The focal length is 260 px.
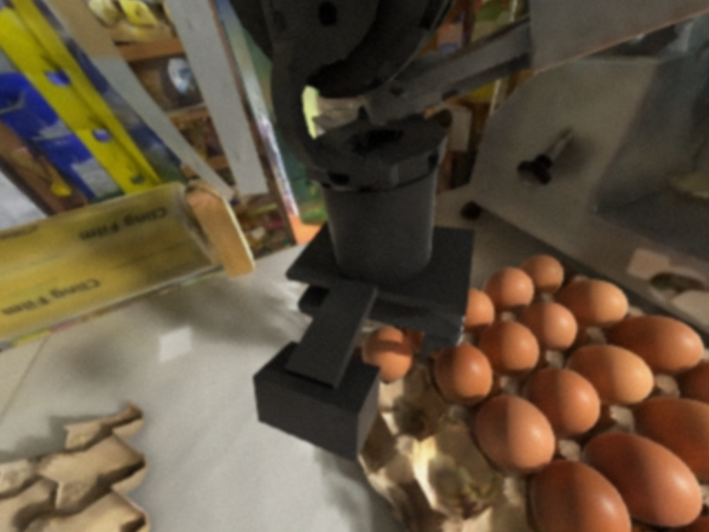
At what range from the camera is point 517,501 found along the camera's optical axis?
151 millimetres

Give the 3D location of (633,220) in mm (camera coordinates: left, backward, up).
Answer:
(-289, -271, 47)

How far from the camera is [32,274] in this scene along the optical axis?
290mm

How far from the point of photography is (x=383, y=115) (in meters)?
0.099

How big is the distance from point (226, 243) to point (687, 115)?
0.533 m

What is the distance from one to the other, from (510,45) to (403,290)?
0.324ft

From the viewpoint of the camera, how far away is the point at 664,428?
0.161 metres

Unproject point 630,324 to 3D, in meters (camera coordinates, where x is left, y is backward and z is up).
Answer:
(-0.219, -0.207, -0.047)

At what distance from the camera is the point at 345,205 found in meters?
0.115

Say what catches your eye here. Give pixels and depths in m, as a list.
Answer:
- brown egg [390,350]: 0.214 m
- small egg tray [78,510]: 0.192 m

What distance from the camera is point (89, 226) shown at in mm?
303

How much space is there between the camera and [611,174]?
10.56 inches

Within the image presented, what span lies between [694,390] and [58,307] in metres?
0.596

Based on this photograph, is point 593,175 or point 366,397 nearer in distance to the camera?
point 366,397

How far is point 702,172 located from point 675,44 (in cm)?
17.6

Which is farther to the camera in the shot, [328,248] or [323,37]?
[328,248]

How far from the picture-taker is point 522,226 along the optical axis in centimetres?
36.1

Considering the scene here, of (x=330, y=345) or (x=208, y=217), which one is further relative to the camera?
(x=208, y=217)
